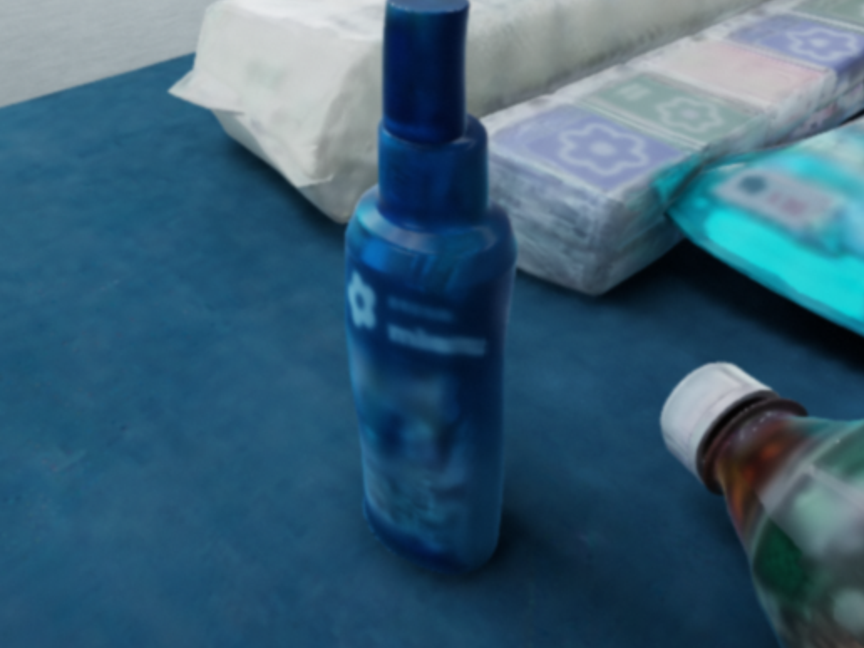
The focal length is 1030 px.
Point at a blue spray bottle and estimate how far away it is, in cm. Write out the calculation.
Location: (441, 486)
Opposite edges: (346, 343), (505, 343)
Apparent size = 505 - 346 = 159 px
True size ≈ 3.8 cm
Depth = focal length × true size / apparent size = 1030 × 3.8 / 159 = 24.6 cm
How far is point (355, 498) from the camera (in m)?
0.298
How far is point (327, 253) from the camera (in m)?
0.412
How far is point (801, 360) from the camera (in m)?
0.345
